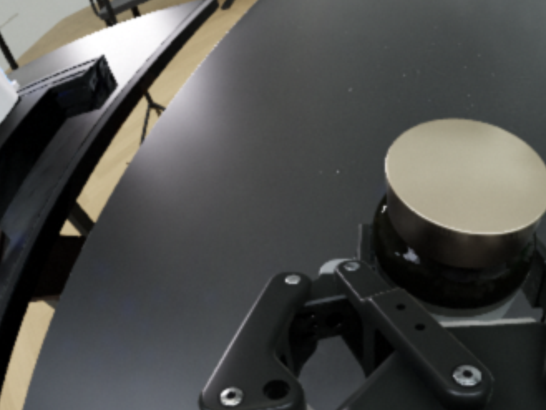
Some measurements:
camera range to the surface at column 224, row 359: 0.086 m
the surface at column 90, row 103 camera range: 0.438 m
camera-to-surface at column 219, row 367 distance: 0.083 m
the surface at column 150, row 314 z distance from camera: 0.243 m
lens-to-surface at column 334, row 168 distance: 0.286 m
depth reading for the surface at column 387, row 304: 0.089 m
